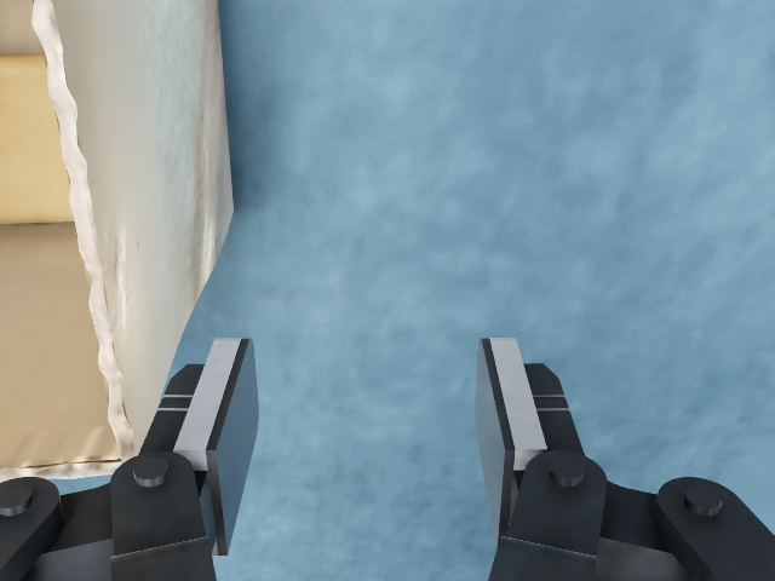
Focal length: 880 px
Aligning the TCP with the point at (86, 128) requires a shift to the left.
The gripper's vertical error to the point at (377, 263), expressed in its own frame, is 2.5 inches down.
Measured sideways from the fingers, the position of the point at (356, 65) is 0.3 inches to the left.
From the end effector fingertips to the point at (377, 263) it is 7.9 inches.
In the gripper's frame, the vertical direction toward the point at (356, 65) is up.
